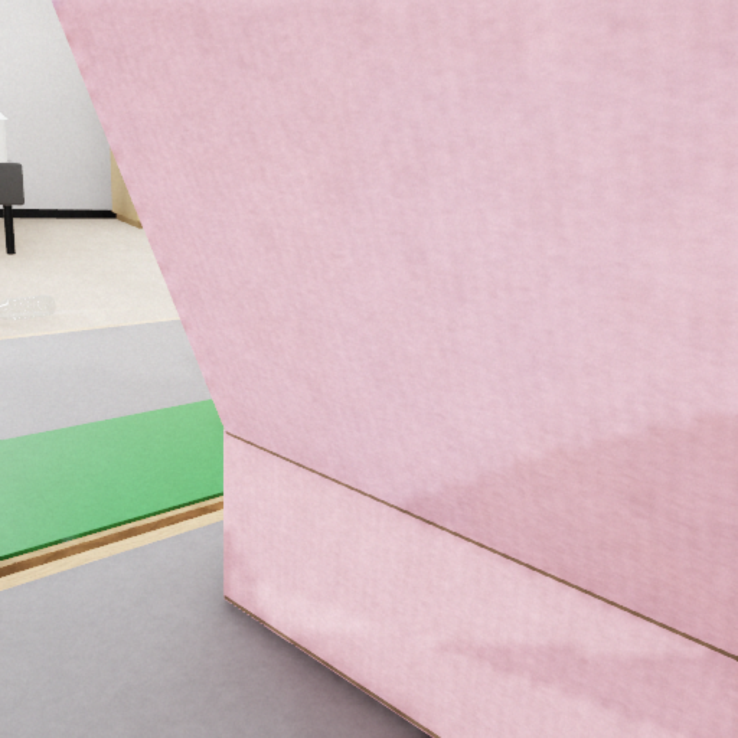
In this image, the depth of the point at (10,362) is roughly 728 mm.
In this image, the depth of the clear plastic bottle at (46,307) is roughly 1941 mm.
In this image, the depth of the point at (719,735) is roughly 212 mm.
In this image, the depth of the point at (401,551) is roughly 283 mm.
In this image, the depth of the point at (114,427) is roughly 572 mm.
